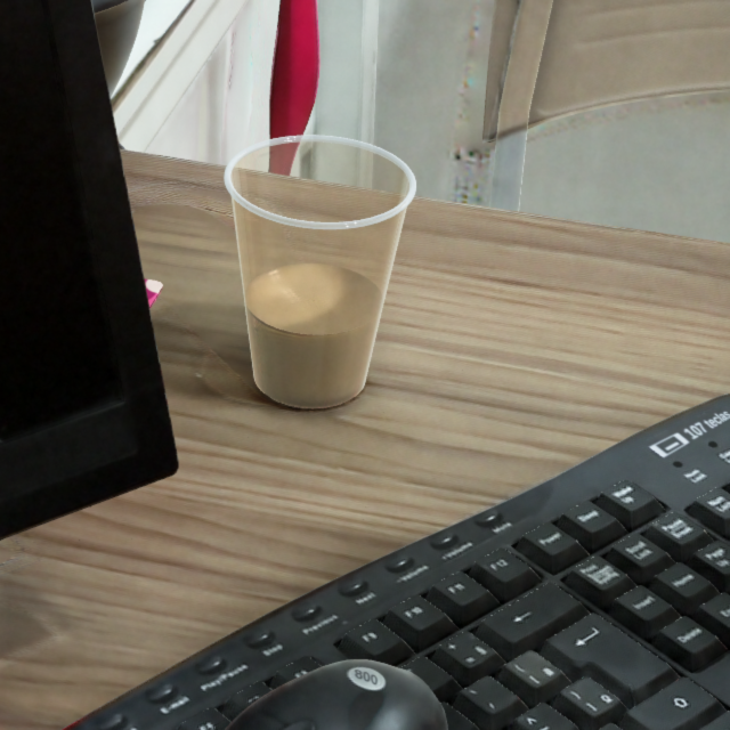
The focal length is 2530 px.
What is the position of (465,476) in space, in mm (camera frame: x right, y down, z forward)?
(37, 41, 924)

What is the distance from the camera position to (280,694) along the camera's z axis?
725 millimetres

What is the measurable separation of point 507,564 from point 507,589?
0.01m

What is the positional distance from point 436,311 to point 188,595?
21.2 centimetres

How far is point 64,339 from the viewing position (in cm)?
75.8

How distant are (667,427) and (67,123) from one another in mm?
267

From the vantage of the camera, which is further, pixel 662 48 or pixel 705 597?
pixel 662 48

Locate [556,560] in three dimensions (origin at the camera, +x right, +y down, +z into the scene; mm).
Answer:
(63, 64, 831)

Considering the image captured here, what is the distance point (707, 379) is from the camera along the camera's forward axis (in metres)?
0.99

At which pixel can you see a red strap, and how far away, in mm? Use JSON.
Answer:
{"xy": [305, 65], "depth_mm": 1502}

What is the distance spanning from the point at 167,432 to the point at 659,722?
17.5 cm

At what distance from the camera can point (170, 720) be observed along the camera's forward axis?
2.487 ft

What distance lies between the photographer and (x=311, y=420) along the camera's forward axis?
951 mm

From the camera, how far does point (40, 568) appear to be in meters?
0.87

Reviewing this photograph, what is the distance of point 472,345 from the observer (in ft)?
3.29

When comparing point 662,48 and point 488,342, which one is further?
point 662,48

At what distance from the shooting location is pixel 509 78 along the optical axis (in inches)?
66.83

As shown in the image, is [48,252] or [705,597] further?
[705,597]
